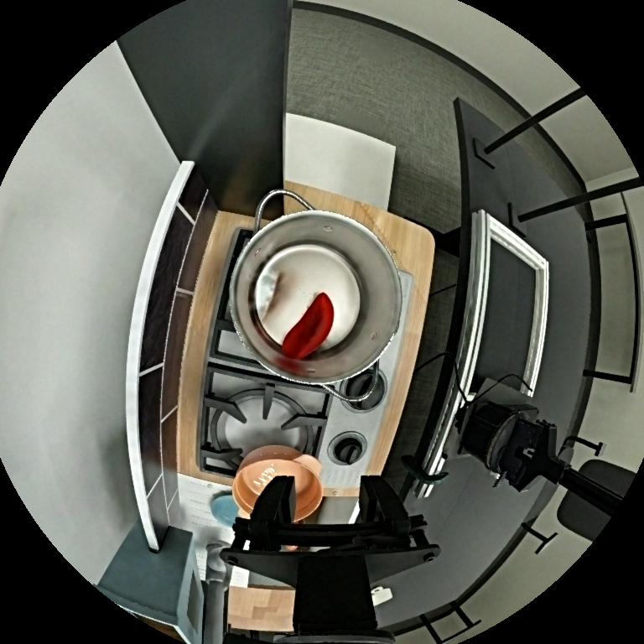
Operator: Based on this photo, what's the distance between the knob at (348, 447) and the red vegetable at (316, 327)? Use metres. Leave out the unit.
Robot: 0.148
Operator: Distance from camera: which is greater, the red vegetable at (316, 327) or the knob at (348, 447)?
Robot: knob
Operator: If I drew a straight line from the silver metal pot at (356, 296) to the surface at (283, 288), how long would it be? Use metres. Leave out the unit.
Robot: 0.072
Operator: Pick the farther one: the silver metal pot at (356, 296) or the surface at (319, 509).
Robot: surface at (319, 509)
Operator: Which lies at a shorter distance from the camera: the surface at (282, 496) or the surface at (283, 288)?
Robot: surface at (282, 496)
